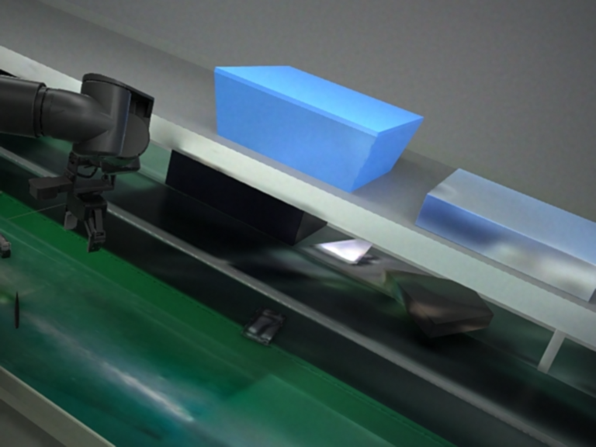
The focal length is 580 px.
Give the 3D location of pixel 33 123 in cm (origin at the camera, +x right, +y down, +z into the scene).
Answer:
(-39.0, -14.8, 86.3)

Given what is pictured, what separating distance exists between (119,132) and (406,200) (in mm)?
617

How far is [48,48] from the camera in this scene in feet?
5.139

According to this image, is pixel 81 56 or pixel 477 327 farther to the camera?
pixel 477 327

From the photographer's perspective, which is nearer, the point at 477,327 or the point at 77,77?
the point at 77,77

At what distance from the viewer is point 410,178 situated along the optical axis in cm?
141.9

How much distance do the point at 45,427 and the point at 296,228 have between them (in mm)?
1029

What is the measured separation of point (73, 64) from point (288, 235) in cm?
84.2

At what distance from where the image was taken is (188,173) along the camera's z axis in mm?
2075

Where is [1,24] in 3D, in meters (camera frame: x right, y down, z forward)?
(-0.844, -0.566, 1.662)

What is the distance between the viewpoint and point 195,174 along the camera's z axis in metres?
2.065

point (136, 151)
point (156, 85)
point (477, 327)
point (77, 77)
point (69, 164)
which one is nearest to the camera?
point (136, 151)

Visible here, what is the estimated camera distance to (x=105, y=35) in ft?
6.387

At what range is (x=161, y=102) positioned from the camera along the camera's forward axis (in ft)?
4.613

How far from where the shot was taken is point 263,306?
1.564 meters

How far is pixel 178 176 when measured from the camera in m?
2.098

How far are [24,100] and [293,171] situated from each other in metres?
0.538

